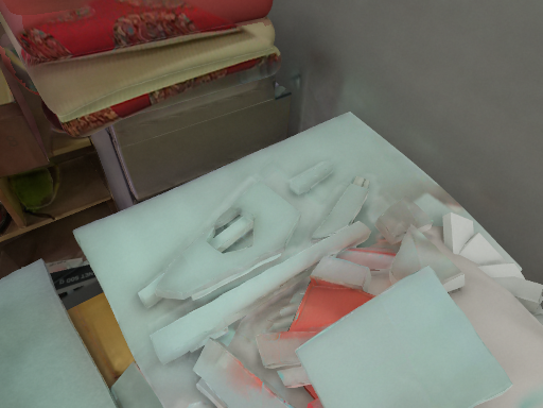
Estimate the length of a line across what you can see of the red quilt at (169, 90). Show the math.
True size: about 38.1 cm
Edges: (62, 126), (280, 54)
Size in pixels = sqrt((280 - 62)^2 + (126 - 54)^2) = 230 px
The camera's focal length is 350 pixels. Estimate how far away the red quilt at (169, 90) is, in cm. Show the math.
Depth = focal length * true size / size in pixels = 350 * 38.1 / 230 = 58.0 cm
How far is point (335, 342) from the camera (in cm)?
26.4
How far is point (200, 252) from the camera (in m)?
0.406
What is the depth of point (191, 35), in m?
0.551
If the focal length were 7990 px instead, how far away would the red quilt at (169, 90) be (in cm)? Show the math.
Depth = focal length * true size / size in pixels = 7990 * 38.1 / 230 = 1323.6 cm
